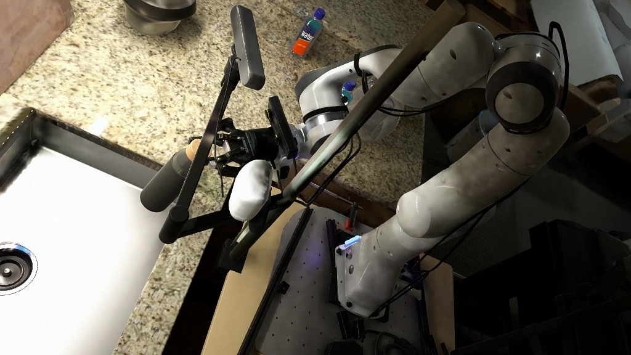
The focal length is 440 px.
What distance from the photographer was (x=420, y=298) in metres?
1.13

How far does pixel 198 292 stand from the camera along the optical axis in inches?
68.78

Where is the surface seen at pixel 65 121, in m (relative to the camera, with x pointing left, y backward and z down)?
(0.566, -0.989, -0.126)

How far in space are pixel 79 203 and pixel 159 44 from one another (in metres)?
0.48

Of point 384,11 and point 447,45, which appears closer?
point 447,45

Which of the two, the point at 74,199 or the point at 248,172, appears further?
the point at 74,199

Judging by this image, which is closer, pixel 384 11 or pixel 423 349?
pixel 423 349

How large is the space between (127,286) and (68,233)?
0.19m

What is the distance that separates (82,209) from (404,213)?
30.62 inches

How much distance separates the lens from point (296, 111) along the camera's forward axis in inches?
52.91

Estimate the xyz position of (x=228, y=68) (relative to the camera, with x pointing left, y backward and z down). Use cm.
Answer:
(15.8, -80.0, -19.9)

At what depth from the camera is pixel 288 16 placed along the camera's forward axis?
4.760 ft

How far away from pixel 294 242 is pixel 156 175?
1.274 ft

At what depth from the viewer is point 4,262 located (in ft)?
3.19

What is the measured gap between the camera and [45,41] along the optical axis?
3.421ft

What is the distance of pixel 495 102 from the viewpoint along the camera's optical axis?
0.67m

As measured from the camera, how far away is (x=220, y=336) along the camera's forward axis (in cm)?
96.4
